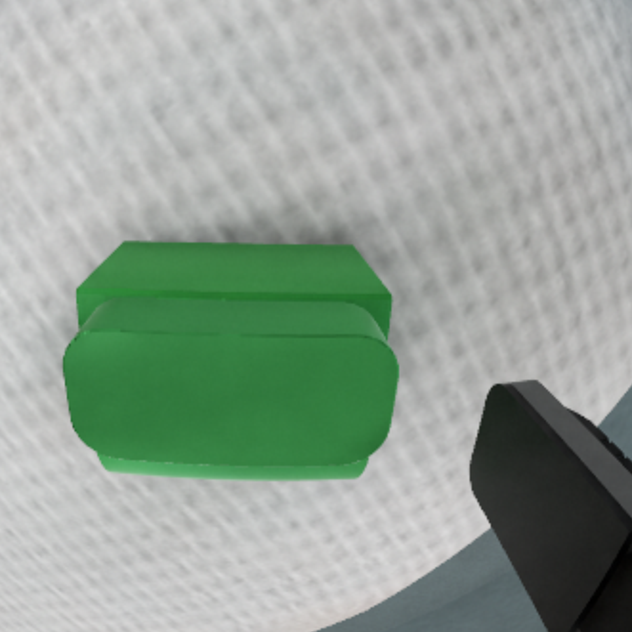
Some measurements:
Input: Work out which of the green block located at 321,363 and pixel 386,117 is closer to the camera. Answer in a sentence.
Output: In this photo, of the green block located at 321,363 and pixel 386,117, the one closer to the camera is the green block located at 321,363.
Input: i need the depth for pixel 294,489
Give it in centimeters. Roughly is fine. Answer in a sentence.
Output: Pixel 294,489 is at a depth of 16 cm.
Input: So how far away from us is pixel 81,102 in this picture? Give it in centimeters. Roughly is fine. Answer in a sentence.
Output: In this image, the depth of pixel 81,102 is roughly 11 cm.
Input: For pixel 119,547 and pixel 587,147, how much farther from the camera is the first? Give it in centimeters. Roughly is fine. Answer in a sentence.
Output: Behind pixel 587,147, at a greater camera distance, sits pixel 119,547, by 4 cm.
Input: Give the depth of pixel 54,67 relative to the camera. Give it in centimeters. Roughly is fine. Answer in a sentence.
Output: The distance from the camera to pixel 54,67 is 10 cm.
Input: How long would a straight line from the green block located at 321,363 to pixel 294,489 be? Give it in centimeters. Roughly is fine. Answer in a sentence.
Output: The direct distance between the green block located at 321,363 and pixel 294,489 works out to 9 cm.
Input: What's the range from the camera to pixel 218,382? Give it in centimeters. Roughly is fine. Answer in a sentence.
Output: Looking through the camera, pixel 218,382 is about 8 cm away.
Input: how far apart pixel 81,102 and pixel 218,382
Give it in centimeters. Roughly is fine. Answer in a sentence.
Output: The straight-line distance between pixel 81,102 and pixel 218,382 is 8 cm.
